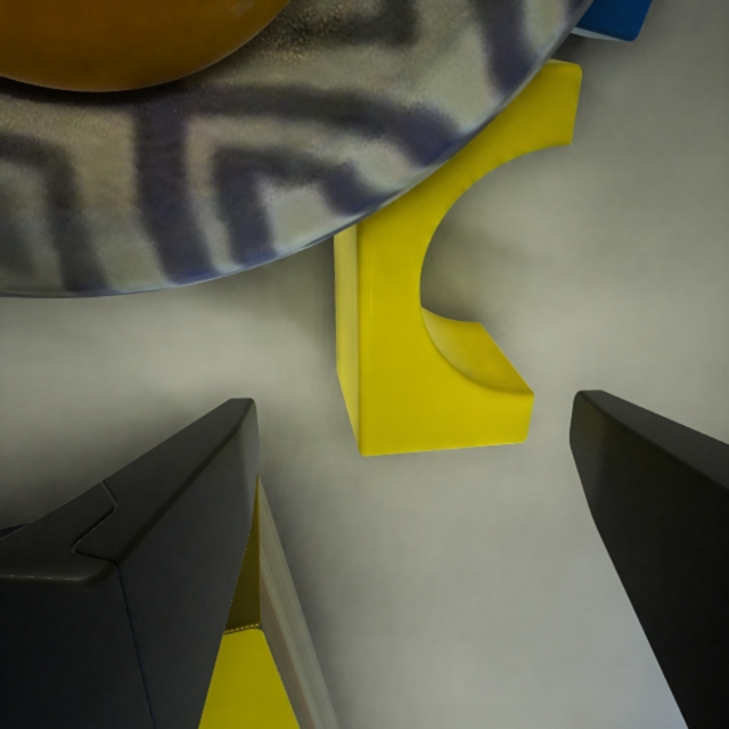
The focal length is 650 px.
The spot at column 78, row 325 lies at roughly 122 mm from the camera.
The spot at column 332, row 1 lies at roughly 89 mm from the camera.
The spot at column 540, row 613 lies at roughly 185 mm from the camera.
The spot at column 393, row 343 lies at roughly 99 mm from the camera.
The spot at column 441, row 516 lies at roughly 160 mm from the camera.
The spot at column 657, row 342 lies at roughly 144 mm from the camera.
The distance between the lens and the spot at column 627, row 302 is 138 mm.
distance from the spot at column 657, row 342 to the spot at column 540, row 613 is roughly 87 mm
